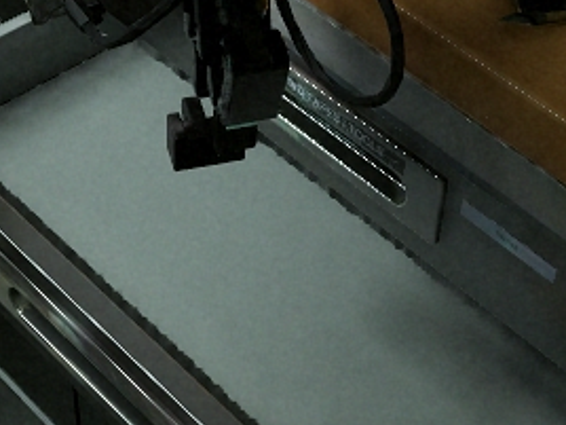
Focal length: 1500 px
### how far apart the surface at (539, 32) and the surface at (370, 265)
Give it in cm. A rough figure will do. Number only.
26

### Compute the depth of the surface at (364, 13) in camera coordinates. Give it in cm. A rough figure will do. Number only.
79

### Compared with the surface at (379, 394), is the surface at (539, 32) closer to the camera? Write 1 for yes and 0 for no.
1

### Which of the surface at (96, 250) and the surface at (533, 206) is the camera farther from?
surface at (96, 250)

